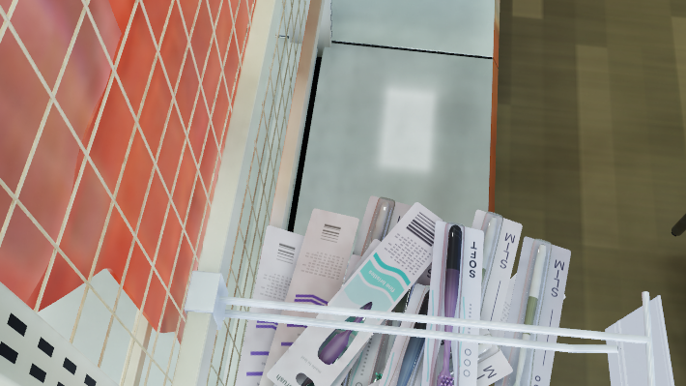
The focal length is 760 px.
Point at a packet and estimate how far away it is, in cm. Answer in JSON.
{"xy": [388, 275], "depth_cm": 74.9}
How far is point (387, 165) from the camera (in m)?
1.427
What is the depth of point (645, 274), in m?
1.481
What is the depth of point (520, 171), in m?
1.582
